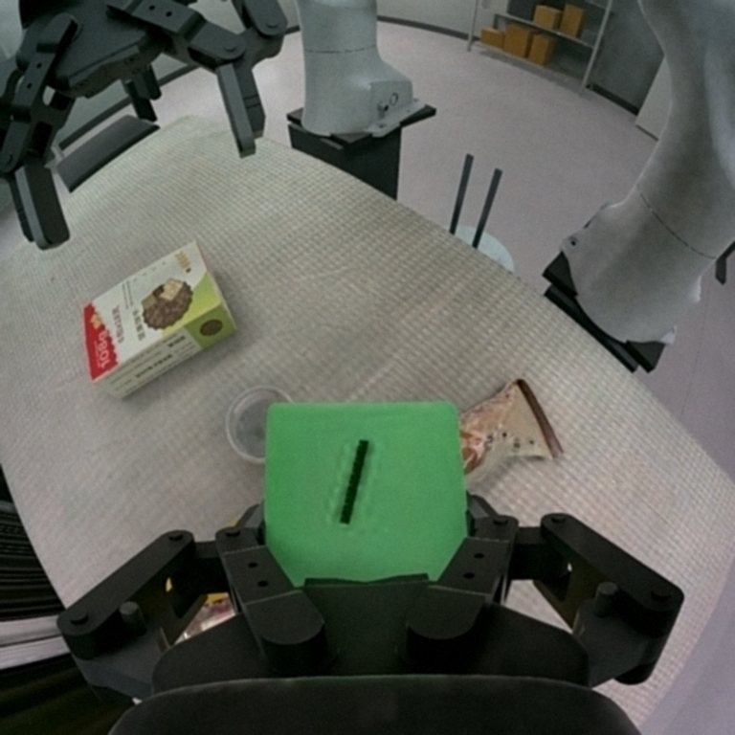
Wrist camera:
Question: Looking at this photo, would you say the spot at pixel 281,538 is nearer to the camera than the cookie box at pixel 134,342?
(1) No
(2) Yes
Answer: 2

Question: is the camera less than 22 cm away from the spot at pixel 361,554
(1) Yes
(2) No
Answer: 1

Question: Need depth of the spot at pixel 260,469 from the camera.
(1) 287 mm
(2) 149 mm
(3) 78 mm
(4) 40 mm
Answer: 1

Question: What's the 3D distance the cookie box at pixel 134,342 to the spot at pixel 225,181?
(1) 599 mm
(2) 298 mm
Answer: 2

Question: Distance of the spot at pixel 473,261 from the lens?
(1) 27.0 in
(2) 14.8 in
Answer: 2

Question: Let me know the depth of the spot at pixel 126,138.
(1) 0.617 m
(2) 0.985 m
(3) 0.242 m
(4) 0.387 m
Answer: 2

